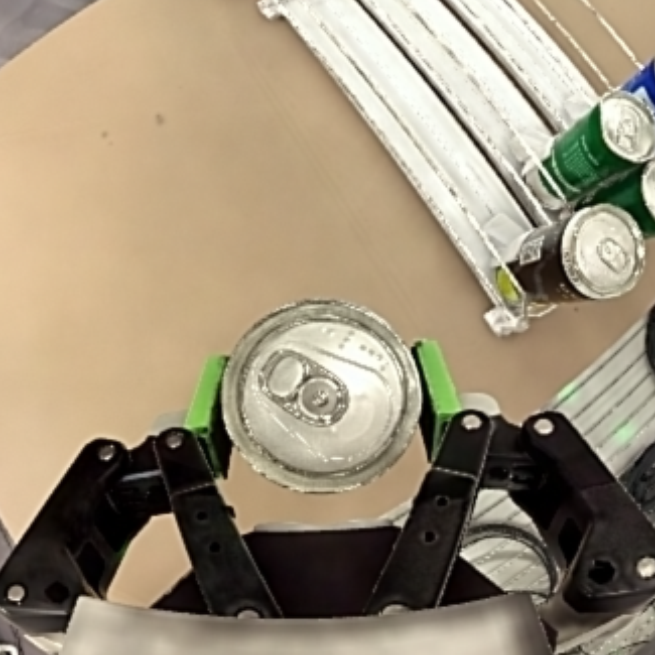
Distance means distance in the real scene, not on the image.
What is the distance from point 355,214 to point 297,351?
27.1 centimetres

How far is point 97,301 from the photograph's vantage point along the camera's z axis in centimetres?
38.3

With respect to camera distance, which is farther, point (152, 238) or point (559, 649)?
point (152, 238)

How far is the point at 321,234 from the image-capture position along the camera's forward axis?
380 millimetres

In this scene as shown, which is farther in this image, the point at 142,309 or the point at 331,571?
the point at 142,309

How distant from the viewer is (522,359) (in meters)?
0.381

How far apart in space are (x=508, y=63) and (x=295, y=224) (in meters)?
0.255

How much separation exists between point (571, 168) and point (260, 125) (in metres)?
0.261

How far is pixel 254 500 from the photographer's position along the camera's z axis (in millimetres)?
386

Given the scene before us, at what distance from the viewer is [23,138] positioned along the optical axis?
38.1 centimetres

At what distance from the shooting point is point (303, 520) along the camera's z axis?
386 millimetres

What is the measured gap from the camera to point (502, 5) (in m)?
0.364

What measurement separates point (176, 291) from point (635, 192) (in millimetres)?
358

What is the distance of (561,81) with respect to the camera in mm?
366

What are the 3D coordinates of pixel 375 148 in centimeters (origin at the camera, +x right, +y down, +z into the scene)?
(4.2, -15.3, 37.8)

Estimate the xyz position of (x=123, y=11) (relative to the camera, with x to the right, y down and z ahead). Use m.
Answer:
(-0.222, -0.320, 0.377)

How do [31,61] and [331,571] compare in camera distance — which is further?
[31,61]
